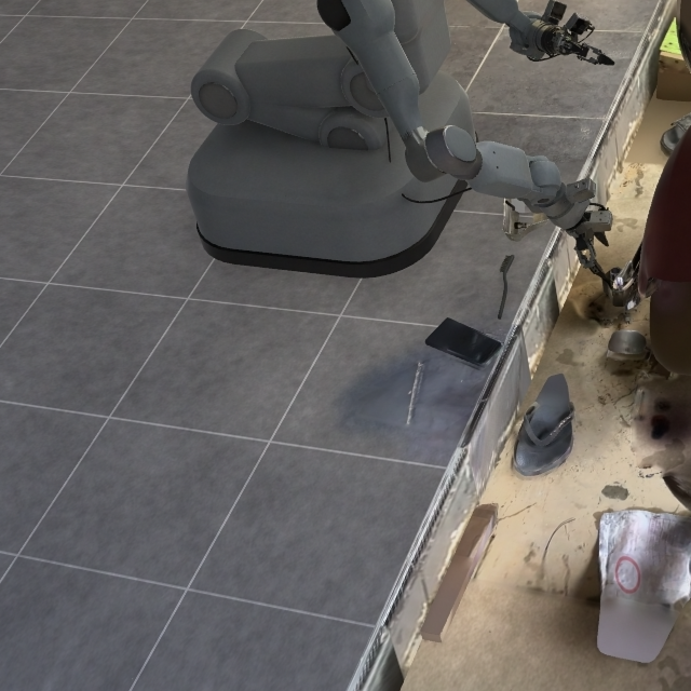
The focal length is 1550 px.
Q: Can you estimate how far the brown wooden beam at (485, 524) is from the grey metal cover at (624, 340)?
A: The distance is about 2 ft.
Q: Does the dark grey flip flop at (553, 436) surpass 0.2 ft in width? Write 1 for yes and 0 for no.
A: 1
